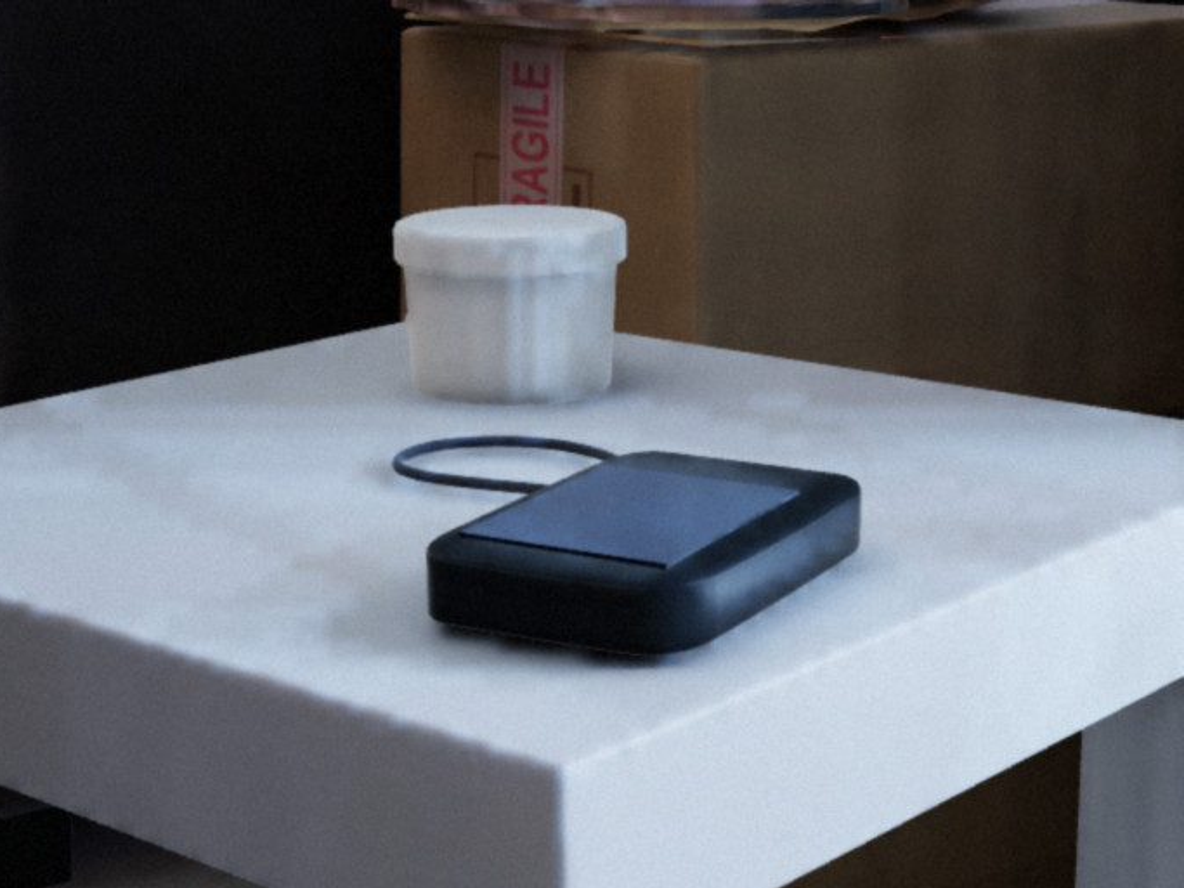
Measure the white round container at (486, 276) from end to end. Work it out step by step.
Real size ≈ 6.4 cm
Endpoints: (407, 305), (614, 305)
Size in the image = 614 - 407 = 207 px
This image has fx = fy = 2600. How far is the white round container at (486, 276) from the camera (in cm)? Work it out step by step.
Distance = focal length × real size / size in the image = 2600 × 6.4 / 207 = 80.4 cm
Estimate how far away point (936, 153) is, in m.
1.10
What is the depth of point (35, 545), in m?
0.64
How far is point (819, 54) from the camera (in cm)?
104.7
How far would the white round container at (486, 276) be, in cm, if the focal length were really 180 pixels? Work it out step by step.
Distance = focal length × real size / size in the image = 180 × 6.4 / 207 = 5.6 cm
